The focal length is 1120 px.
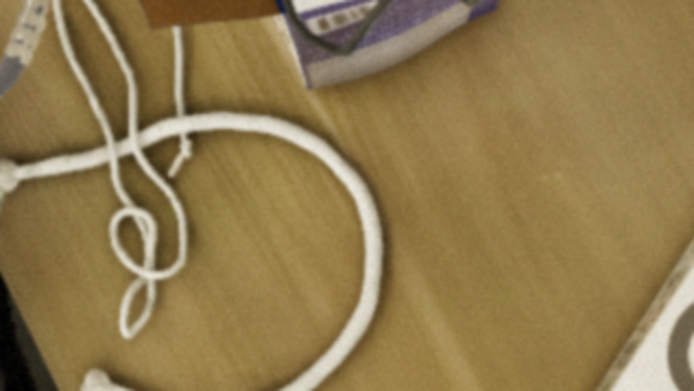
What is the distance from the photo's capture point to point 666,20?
0.894m

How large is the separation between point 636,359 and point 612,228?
0.113 metres

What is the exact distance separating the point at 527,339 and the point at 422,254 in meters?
0.105

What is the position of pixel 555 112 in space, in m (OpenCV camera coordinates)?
(0.166, -0.066, 0.894)

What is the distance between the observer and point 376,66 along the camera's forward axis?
2.900 ft

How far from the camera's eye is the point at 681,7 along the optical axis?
894mm

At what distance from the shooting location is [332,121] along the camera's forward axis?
90.4 cm

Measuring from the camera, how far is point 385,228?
2.942 feet

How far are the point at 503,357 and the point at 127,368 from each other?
29.8 centimetres

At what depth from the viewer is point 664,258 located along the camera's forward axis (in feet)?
2.896

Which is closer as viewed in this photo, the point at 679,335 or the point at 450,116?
the point at 679,335

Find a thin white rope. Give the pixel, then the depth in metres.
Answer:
(149, 243), 0.889 metres

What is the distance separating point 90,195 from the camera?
91.2 cm

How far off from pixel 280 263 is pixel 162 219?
10.2 cm

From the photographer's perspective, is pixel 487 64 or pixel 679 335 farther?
pixel 487 64

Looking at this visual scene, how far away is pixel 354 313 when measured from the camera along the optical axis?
885 millimetres

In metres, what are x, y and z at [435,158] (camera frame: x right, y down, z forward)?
(0.071, -0.030, 0.898)

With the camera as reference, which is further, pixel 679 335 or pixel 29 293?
pixel 29 293
